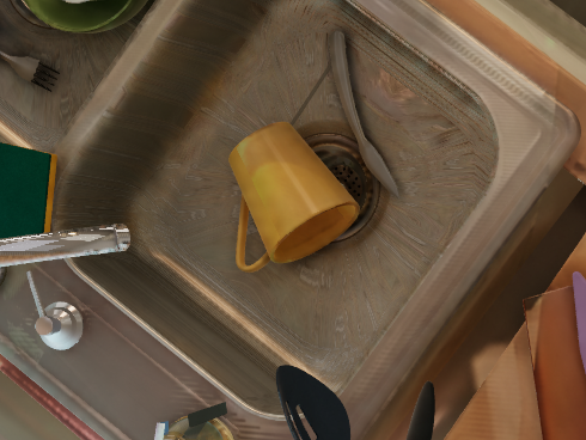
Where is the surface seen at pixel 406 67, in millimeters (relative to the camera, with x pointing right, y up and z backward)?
(118, 159, -3387)

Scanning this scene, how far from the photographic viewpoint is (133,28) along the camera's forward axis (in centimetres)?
348.7

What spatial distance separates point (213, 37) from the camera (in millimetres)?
3378

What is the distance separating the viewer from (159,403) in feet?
10.708

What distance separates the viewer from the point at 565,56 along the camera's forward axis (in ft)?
10.915

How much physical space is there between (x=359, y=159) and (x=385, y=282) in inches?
5.25

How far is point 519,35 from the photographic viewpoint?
318.2 cm

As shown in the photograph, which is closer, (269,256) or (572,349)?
(572,349)

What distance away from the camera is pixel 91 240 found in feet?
9.916

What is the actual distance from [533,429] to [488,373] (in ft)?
0.257

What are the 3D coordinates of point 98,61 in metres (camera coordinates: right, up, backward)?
(-0.210, 0.171, -3.499)

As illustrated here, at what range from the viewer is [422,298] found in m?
3.186

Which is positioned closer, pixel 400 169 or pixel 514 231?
pixel 514 231

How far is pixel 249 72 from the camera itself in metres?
3.439

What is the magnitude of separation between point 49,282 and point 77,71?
0.304 meters

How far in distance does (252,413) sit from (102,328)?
0.594 feet
